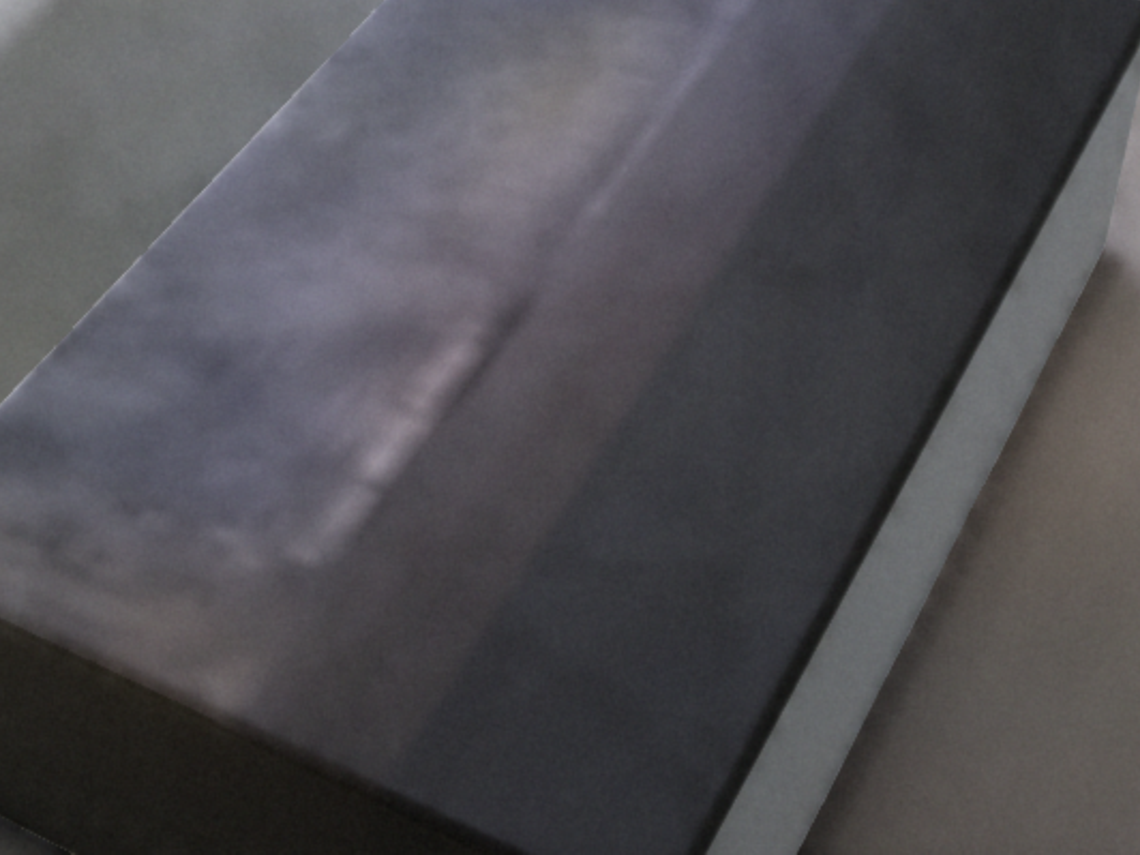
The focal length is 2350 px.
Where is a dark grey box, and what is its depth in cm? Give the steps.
Position in the image: (491, 253)
Edges: (183, 212), (929, 590)
Size in pixels = √((929 − 183)² + (590 − 212)²) = 836 px
Physical size ≈ 20.7 cm
Distance from the camera = focal length × physical size ÷ size in pixels = 2350 × 20.7 ÷ 836 = 58.2 cm
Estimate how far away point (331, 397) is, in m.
0.556
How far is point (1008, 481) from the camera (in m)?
0.640
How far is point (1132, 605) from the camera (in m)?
0.606
